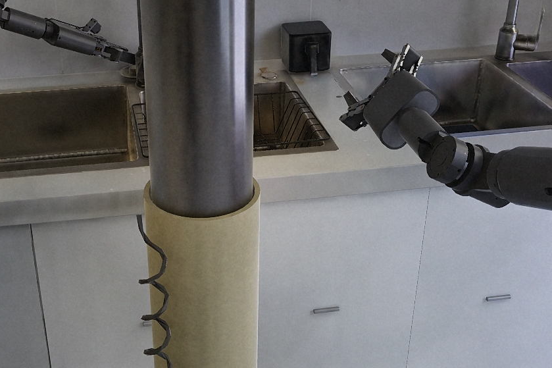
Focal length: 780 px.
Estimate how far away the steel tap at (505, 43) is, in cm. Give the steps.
Physical size ≈ 8.9 cm
Opposite edges: (504, 61), (508, 24)
Size in the image = √((508 - 504)² + (61 - 24)²) = 37 px
Depth = focal length × physical size / size in the image = 780 × 8.9 / 37 = 187.6 cm
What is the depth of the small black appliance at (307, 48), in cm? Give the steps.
Physical size ≈ 12.2 cm
Opposite edges: (281, 48), (330, 48)
Size in the image = 330 - 281 = 49 px
Depth = focal length × physical size / size in the image = 780 × 12.2 / 49 = 194.2 cm
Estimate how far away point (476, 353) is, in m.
1.72
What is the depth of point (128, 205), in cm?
138.2
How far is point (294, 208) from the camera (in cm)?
146.6
